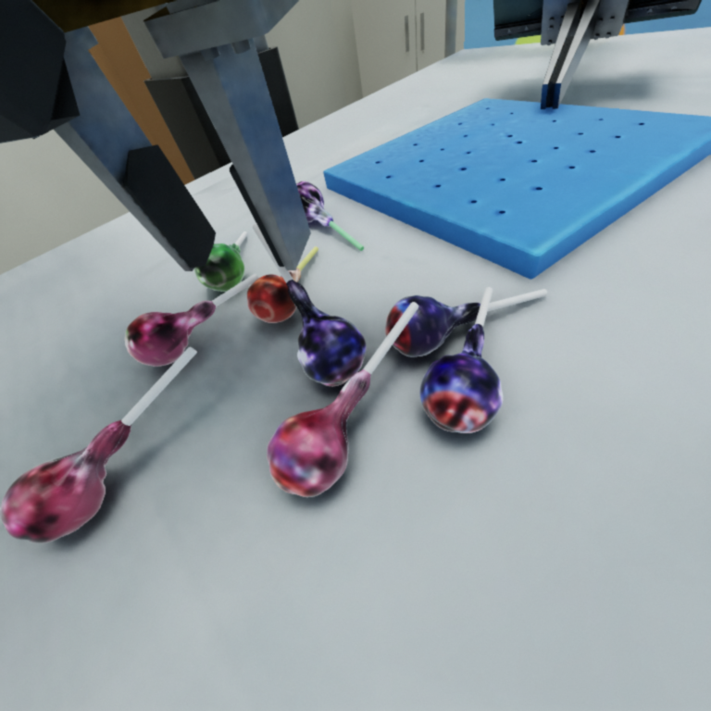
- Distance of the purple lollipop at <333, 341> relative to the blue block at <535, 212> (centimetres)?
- About 14.0 cm
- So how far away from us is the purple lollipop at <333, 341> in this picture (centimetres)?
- About 12.3 cm
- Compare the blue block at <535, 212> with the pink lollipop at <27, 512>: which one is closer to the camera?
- The pink lollipop
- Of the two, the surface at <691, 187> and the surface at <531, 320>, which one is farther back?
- The surface at <691, 187>
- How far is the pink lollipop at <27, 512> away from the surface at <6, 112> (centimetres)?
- About 11.1 cm
